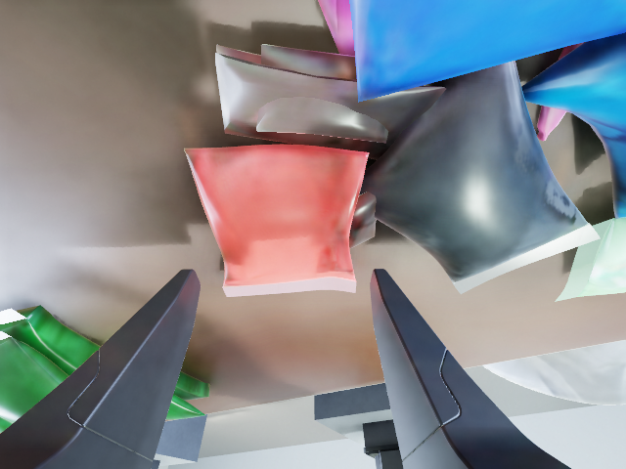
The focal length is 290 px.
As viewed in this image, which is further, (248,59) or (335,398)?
(335,398)

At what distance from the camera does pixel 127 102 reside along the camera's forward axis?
7.9 cm

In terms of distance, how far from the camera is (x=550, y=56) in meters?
0.07

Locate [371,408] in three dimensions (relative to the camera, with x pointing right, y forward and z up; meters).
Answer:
(0.059, 0.295, -0.177)

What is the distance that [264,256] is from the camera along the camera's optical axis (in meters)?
0.10

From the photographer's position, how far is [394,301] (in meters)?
0.09

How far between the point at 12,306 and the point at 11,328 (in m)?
0.01

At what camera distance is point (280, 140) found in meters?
0.08

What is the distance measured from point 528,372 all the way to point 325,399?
0.50 metres

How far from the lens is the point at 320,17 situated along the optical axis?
66 mm

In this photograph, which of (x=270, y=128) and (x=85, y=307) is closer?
(x=270, y=128)

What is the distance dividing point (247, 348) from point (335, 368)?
6.7cm

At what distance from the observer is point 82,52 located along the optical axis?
0.231 ft

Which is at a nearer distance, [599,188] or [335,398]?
[599,188]

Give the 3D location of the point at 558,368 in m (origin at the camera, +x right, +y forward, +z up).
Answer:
(0.480, 0.568, -0.262)

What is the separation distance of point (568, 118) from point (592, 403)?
2.297 feet

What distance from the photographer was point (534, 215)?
0.08 m
